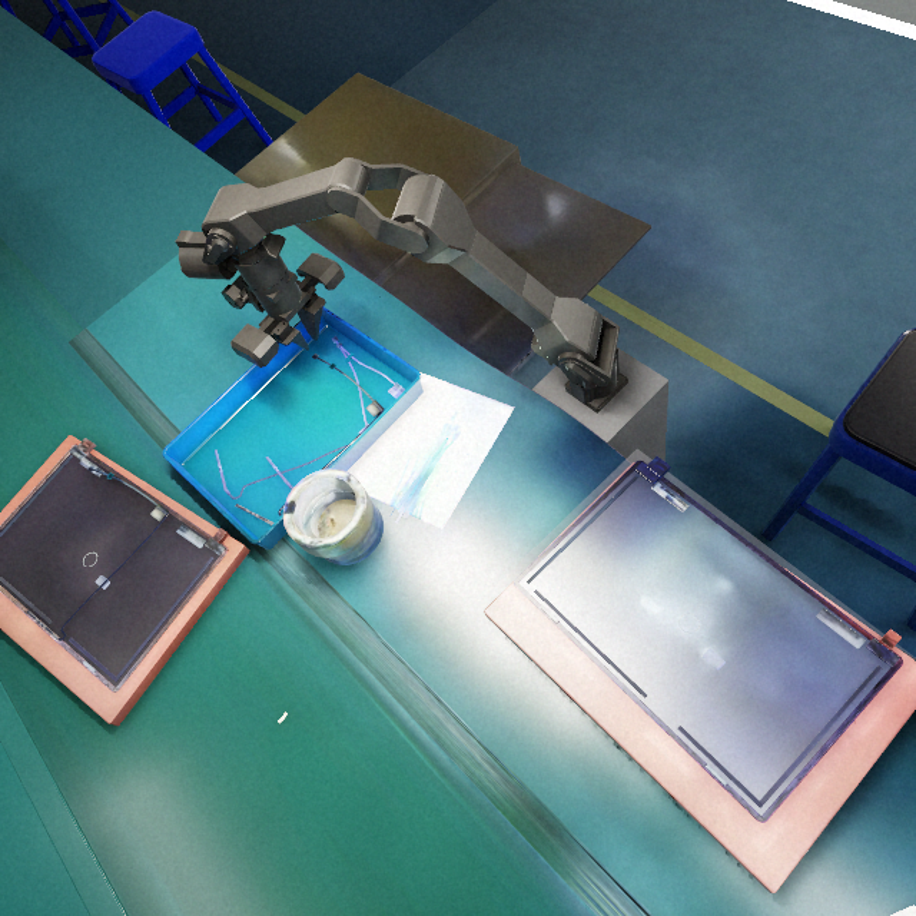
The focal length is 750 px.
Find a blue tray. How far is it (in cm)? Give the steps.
Location: (245, 431)
Opposite edges: (212, 505), (373, 340)
Size in pixels = sqrt((373 - 212)^2 + (505 - 340)^2) = 231 px
Actual size ≈ 34.1 cm
Distance from the camera = focal length * actual size / size in pixels = 750 * 34.1 / 231 = 110.7 cm
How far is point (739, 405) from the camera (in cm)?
181.1
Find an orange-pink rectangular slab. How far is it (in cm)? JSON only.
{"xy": [105, 706], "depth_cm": 96.4}
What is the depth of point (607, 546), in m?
0.917
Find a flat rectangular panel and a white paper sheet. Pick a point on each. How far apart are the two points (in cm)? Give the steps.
Flat rectangular panel: pixel (664, 644), depth ≈ 84.7 cm
White paper sheet: pixel (435, 463), depth ≈ 104.8 cm
Difference in the image plane ≈ 33.5 cm
Depth difference = 104.8 - 84.7 = 20.1 cm
Total distance = sqrt(difference in the image plane^2 + depth difference^2) = sqrt(33.5^2 + 20.1^2) = 39.1 cm
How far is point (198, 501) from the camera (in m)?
1.110
